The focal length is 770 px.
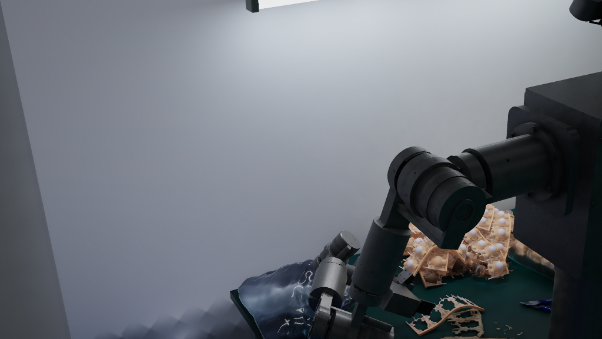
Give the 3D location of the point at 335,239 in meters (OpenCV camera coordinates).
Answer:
(0.069, 0.140, 1.538)

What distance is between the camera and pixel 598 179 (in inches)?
47.89

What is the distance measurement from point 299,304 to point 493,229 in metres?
0.565

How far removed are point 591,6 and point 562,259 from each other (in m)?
0.423

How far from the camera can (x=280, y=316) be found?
1.757 metres

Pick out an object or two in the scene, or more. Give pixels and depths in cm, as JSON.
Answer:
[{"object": "blue handled cutting pliers", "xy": [535, 303], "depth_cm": 181.6}]

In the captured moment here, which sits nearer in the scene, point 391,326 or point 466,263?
point 391,326

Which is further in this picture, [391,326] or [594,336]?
[594,336]

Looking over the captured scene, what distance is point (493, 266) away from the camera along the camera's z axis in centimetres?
190.3

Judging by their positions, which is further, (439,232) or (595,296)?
(595,296)

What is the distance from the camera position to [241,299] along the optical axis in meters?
1.865

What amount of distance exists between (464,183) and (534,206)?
0.299 meters

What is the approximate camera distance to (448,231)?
3.709ft

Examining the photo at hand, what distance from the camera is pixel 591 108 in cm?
121.2

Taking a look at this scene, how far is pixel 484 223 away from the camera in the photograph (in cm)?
199.5

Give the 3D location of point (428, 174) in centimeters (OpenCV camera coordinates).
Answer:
(19.1, 0.8, 115.8)

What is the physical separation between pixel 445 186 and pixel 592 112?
0.909ft

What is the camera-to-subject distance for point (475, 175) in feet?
3.853
